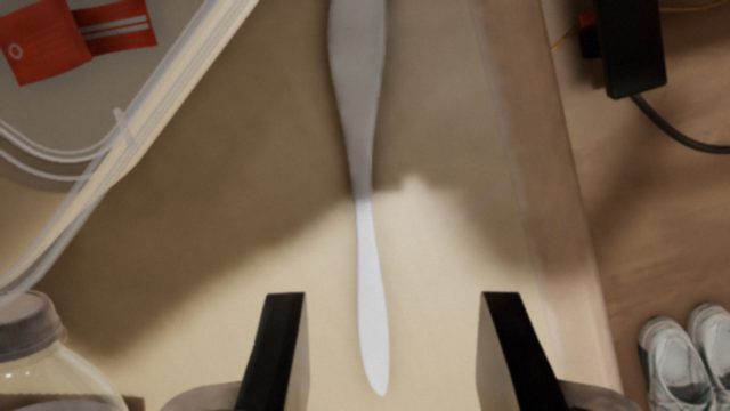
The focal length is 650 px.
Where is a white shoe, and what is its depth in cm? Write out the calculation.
Pixel: (673, 387)
Opposite edges: (642, 371), (701, 360)
Size in pixels = sqrt((701 - 642)^2 + (371 - 360)^2) = 60 px
Physical size ≈ 9.7 cm
Distance from the camera = focal length * physical size / size in pixels = 650 * 9.7 / 60 = 105.1 cm
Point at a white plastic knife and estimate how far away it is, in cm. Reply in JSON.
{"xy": [354, 96], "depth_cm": 21.0}
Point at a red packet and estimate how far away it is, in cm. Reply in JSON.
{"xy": [56, 38], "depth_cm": 20.1}
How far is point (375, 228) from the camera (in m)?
0.229
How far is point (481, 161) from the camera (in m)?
0.221
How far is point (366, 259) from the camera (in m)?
0.229
